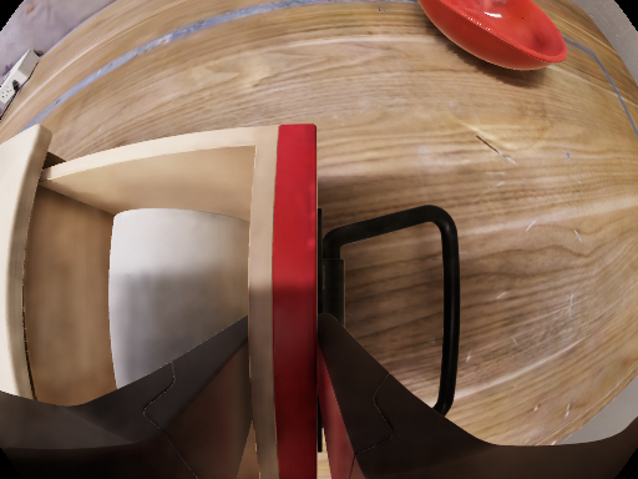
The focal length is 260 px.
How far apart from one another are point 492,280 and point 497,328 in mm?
33

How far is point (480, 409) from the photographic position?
0.428ft

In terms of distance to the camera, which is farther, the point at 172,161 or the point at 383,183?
the point at 383,183

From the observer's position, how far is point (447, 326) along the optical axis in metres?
0.098

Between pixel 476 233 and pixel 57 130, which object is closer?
pixel 476 233

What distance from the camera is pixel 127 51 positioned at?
0.195 m

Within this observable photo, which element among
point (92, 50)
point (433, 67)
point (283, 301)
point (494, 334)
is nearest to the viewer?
point (283, 301)

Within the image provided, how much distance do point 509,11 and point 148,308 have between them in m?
0.388

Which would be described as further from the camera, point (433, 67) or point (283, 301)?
point (433, 67)

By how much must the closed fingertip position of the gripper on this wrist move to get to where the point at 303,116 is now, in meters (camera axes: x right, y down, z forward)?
(-0.001, -0.111, 0.090)

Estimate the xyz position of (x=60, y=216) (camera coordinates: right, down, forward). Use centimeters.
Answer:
(-11.7, -1.0, 7.7)

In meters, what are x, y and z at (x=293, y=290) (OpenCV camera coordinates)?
(-0.005, 0.011, 0.055)

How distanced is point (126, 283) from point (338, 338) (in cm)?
7.1

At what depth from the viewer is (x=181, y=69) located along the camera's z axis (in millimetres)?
181

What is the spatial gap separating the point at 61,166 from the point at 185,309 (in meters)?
0.074

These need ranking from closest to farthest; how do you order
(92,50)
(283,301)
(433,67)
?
(283,301), (433,67), (92,50)

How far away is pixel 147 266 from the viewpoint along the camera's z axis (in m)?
0.072

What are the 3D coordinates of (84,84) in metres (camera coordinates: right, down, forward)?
(-0.299, -0.198, 0.194)

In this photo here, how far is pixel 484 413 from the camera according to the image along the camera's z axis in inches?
5.10

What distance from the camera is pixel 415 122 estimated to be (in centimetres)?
16.2

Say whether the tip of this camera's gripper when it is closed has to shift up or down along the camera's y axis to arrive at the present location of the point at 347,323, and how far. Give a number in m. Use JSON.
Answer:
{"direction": "down", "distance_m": 0.021}

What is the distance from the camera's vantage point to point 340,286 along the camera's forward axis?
0.309ft

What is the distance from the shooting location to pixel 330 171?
0.159m

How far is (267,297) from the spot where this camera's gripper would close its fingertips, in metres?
0.026

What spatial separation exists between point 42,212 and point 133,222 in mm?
54

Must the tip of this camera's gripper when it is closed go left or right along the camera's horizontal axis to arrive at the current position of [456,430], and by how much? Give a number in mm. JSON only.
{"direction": "right", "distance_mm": 27}

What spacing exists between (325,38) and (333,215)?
0.524 ft
